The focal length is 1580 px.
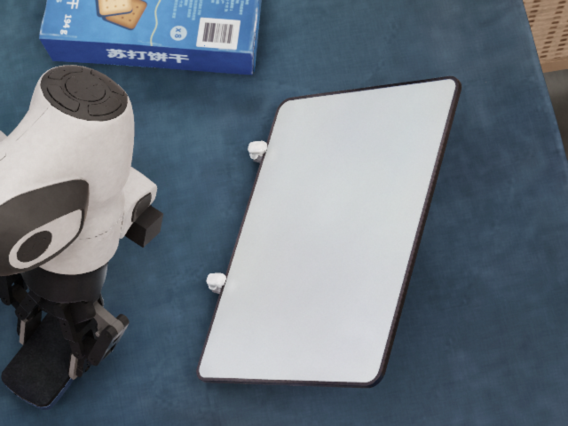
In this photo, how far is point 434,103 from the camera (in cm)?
143.1

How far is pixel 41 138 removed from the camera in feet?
3.947

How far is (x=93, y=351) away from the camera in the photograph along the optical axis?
141.3 cm

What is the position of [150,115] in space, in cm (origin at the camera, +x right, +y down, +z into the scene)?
(-13.5, -9.8, 160.3)

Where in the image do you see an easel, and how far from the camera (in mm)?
(255, 152), 1555 mm

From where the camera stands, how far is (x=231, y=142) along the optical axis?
159.3 cm

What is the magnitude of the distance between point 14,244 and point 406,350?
1.531ft

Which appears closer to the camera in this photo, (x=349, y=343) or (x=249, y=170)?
(x=349, y=343)

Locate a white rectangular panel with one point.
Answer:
(338, 291)

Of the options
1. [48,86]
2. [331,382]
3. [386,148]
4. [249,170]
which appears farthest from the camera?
[249,170]

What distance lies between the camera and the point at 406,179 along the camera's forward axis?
1.409 m

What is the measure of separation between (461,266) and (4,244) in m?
0.523

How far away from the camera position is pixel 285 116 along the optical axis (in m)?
1.561

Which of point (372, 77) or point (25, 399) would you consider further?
point (372, 77)

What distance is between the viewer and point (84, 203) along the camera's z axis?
4.039ft

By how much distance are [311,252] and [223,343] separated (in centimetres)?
11.9

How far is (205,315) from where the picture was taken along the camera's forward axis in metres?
1.525

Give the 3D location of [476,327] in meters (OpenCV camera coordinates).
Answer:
(0.185, 0.110, 1.524)

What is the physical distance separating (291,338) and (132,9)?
1.311 feet
